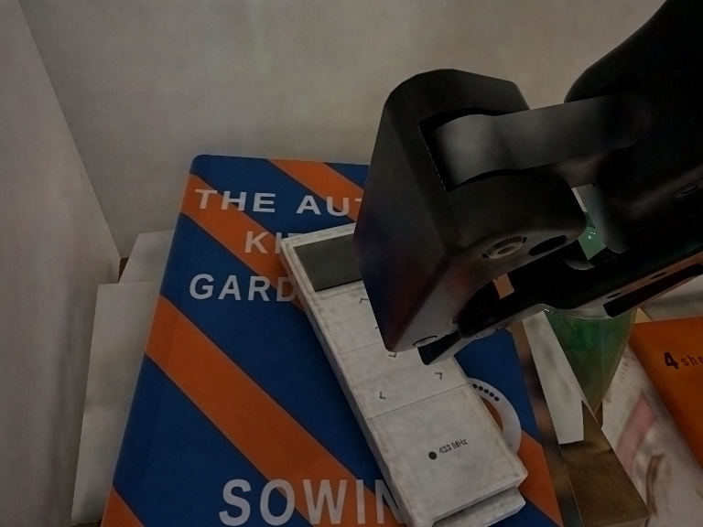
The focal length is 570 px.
1. Give me the depth of the spot at (305, 26). I need it in cm. Roughly is fine. Number only.
30
2. Out of the spot at (470, 196) and the spot at (256, 457), which is closer in?
spot at (470, 196)
3. The spot at (124, 365) is how far from the camera? I need it in cm. Roughly is fine. Number only.
24
4. If I'm looking through this camera, how far away is the spot at (340, 307)? I need it in cm. Roughly is fine. Number only.
22
5. is the spot at (219, 393) closer than 32 cm to the camera
Write 1 for yes and 0 for no.
1
6. depth from camera for the spot at (514, 10)
I need it in cm. Roughly is fine. Number only.
32
